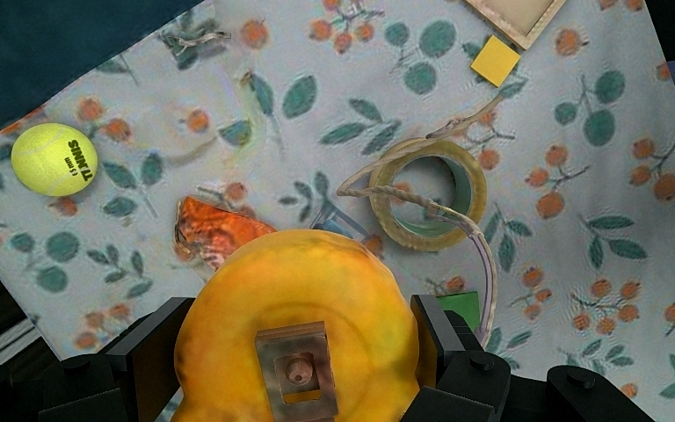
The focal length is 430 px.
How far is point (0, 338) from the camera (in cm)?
80.9
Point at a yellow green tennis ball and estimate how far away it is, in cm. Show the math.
Position in the image: (59, 148)
Edges: (54, 123), (54, 196)
Size in the image = 196 - 123 = 73 px
True size ≈ 6.5 cm
Depth = focal length * true size / size in the image = 430 * 6.5 / 73 = 38.3 cm
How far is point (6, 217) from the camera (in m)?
0.446
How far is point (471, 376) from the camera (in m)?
0.089
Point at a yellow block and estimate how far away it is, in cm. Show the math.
Position in the image: (489, 59)
Edges: (480, 51), (509, 72)
Size in the image = sqrt((509 - 480)^2 + (72 - 51)^2) = 36 px
True size ≈ 3.5 cm
Depth = focal length * true size / size in the image = 430 * 3.5 / 36 = 41.8 cm
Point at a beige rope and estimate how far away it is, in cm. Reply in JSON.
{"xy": [489, 267], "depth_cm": 15.5}
